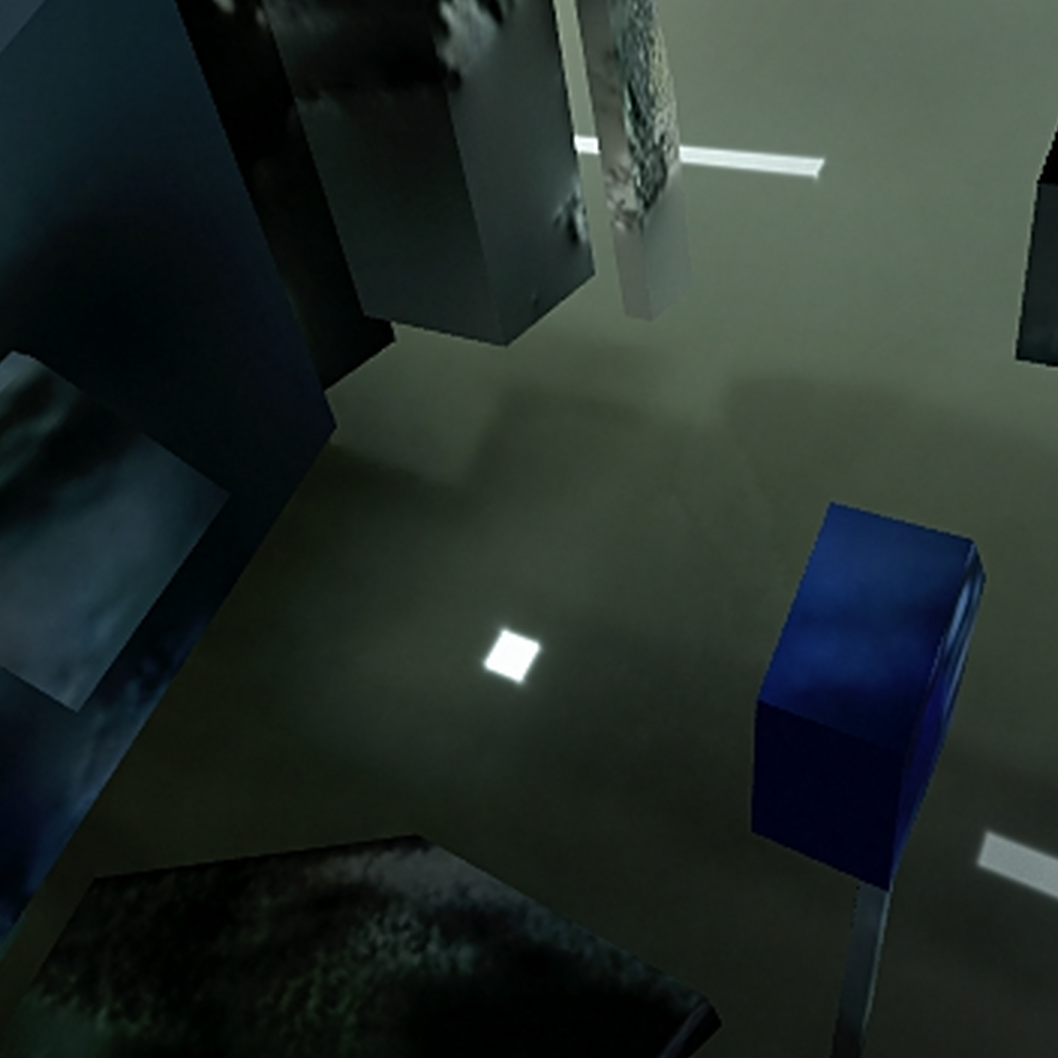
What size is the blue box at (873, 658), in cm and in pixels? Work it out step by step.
Actual size ≈ 15.1 cm
Opposite edges: (800, 853), (923, 526)
Size in the image = √((923 − 800)² + (853 − 526)²) = 349 px
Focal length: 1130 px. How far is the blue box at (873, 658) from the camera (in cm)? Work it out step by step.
Distance from the camera = focal length × actual size ÷ size in the image = 1130 × 15.1 ÷ 349 = 48.9 cm
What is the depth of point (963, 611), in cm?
48.4
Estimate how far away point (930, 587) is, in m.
0.465
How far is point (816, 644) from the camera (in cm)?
47.1
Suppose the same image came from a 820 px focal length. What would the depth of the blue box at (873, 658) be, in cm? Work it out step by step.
Distance from the camera = focal length × actual size ÷ size in the image = 820 × 15.1 ÷ 349 = 35.5 cm
